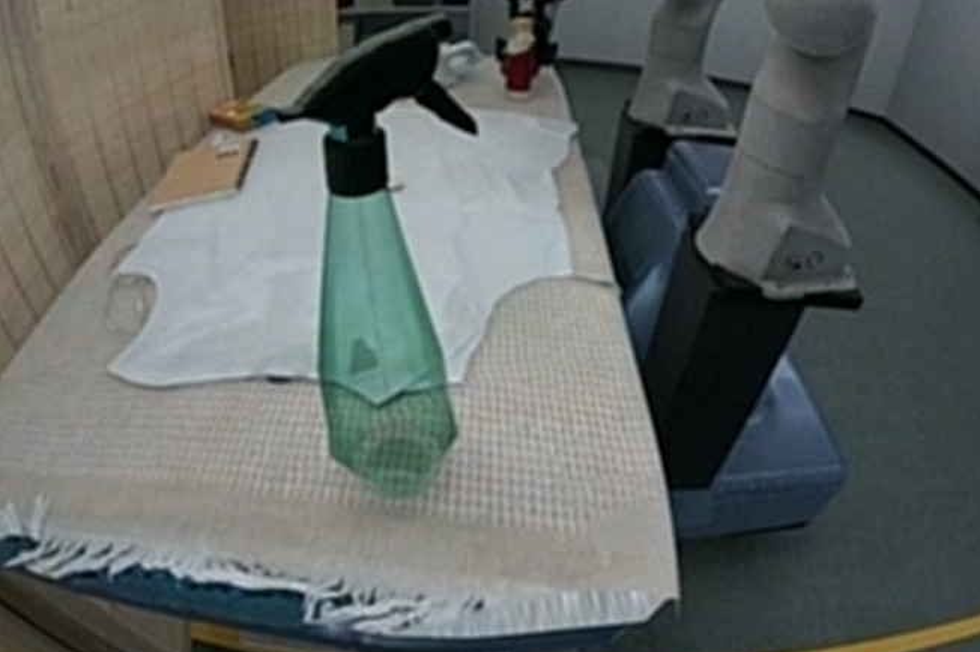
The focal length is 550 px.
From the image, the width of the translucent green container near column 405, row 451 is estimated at 7.3 centimetres.
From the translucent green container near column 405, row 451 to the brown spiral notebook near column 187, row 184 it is 67.4 centimetres.
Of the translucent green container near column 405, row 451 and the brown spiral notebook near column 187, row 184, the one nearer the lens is the translucent green container.
